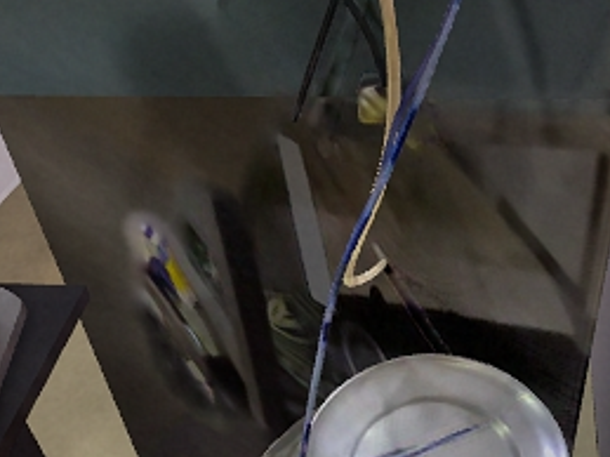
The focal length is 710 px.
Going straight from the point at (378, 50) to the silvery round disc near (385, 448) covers 34.7 centimeters.
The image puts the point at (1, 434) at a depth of 39.4 centimeters.
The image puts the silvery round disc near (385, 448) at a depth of 63.9 centimeters.
